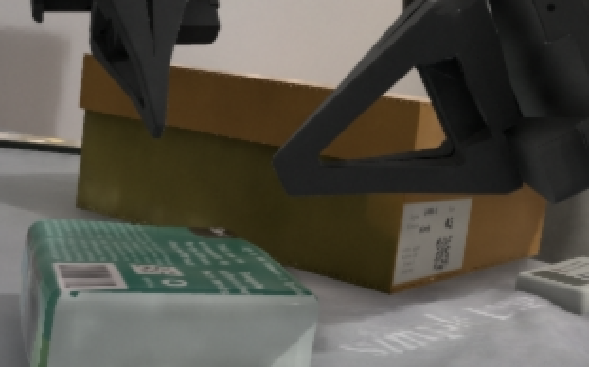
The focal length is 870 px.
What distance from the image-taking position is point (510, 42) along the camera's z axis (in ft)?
1.030

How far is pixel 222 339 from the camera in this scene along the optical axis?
0.310 m

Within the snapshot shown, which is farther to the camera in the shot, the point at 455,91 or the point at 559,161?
the point at 455,91

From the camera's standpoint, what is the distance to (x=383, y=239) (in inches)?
20.43

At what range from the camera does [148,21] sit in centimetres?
44.8

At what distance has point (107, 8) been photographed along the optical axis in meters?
0.451

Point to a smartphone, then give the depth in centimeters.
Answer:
[71, 148], 99.9 centimeters

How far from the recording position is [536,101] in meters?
0.314

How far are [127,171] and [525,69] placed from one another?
39.3 cm

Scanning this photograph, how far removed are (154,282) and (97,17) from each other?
0.208m

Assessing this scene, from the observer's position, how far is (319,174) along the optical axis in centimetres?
29.5

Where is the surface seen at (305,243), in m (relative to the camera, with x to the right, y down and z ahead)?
(0.007, 0.038, 0.553)

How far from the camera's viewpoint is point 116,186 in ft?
2.140

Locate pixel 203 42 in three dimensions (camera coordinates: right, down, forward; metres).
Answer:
(-0.053, -0.083, 0.522)

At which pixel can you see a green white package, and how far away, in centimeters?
(230,320), 30.9 centimeters

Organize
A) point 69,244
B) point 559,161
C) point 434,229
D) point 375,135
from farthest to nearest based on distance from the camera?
point 434,229 > point 375,135 > point 69,244 > point 559,161

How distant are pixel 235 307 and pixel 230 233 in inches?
4.47

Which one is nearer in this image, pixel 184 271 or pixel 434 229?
pixel 184 271

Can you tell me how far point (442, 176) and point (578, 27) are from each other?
0.226 feet
